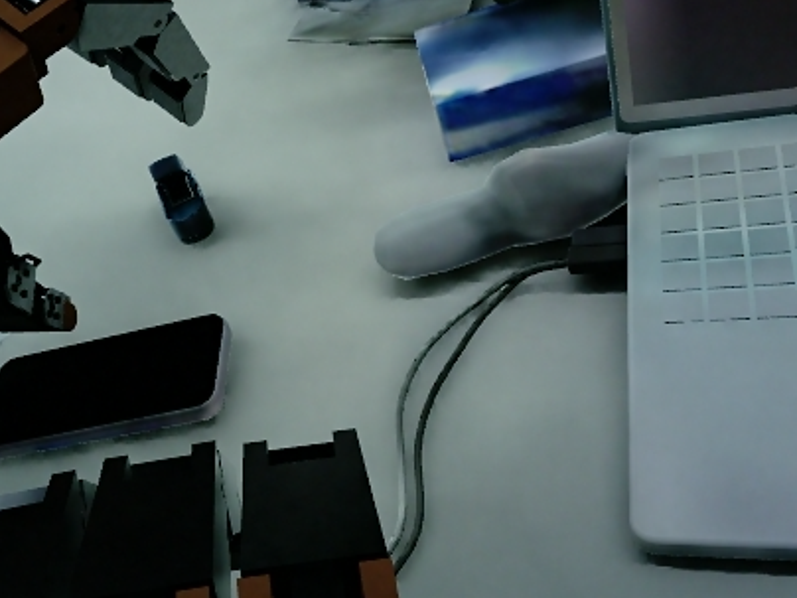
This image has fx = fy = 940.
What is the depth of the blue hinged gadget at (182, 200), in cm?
64.4
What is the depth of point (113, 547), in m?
0.214
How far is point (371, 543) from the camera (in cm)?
20.0
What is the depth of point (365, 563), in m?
0.186
